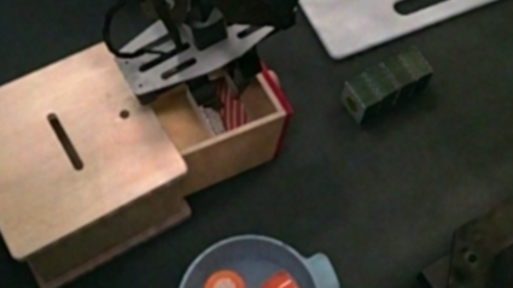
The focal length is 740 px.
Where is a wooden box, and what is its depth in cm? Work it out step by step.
Pixel: (38, 142)
Opposite edges: (30, 73), (121, 255)
Span in the image = √((121 - 30)² + (255 - 73)²) = 203 px
Physical span ≈ 18.0 cm
Distance from the camera = focal length · physical span / span in the image = 740 · 18.0 / 203 = 65.6 cm
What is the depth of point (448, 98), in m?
0.800
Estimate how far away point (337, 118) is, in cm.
77.2
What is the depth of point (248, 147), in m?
0.683
